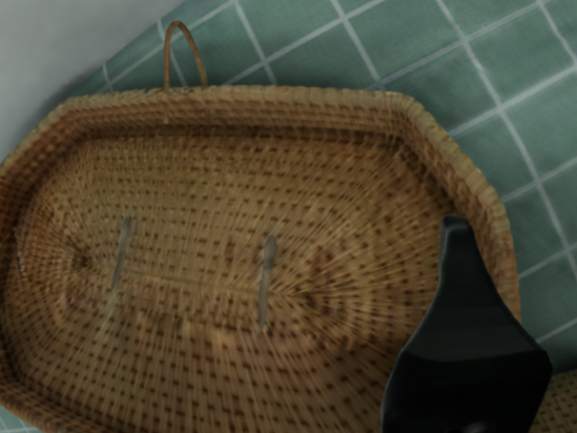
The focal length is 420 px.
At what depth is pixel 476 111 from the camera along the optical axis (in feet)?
0.579

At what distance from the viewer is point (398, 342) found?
0.152 m

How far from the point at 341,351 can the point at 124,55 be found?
20.1 centimetres

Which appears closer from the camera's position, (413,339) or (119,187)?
(413,339)

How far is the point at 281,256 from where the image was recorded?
17.4 centimetres

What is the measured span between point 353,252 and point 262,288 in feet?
0.132

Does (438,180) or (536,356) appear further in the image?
(438,180)

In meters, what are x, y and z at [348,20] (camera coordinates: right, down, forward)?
(0.028, -0.097, 0.189)

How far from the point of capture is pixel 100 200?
0.210m

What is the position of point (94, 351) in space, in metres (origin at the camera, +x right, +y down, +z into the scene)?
(-0.095, 0.067, 0.183)

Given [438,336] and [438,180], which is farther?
[438,180]

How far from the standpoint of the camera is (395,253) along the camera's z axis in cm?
16.3

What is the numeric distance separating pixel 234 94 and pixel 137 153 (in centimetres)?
7.1

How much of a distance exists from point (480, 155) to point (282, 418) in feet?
0.480

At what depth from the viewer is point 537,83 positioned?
0.165 meters

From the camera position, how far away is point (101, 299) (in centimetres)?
19.0

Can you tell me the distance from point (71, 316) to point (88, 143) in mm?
99

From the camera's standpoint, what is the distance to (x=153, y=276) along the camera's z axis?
0.613ft

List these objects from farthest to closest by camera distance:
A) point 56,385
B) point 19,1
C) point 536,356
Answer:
point 56,385 > point 19,1 > point 536,356

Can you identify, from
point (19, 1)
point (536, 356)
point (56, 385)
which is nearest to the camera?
point (536, 356)

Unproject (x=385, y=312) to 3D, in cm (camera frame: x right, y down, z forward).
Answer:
(3.6, 3.8, 15.7)

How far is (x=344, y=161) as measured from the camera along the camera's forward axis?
0.180 meters

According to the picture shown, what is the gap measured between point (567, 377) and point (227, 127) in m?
0.215
